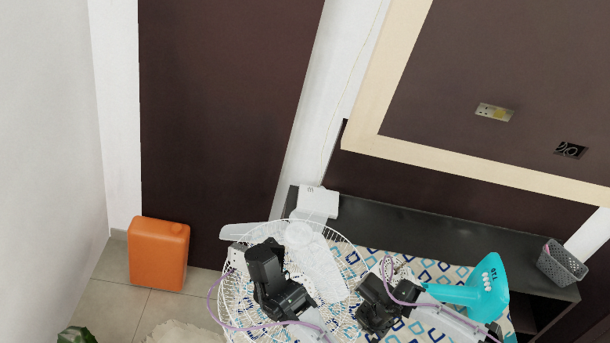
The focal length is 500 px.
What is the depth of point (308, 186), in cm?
207.2
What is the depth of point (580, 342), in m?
2.364
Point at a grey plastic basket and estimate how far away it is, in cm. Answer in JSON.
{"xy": [559, 279], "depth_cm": 206.7}
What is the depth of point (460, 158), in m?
1.817
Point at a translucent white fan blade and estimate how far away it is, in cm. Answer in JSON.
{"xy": [308, 230], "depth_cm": 130.6}
